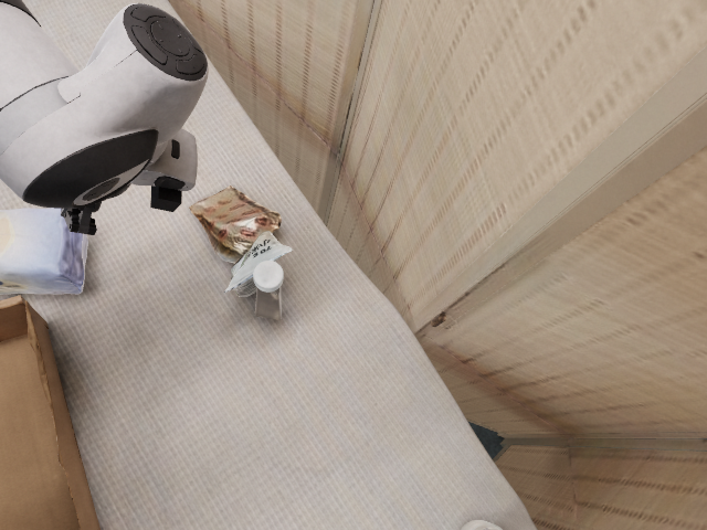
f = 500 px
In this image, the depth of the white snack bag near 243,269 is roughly twenty-nine inches.
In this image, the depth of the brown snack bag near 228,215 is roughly thirty-two inches.
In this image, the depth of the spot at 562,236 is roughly eighteen inches.
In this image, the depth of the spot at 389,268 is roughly thirty-nine inches.
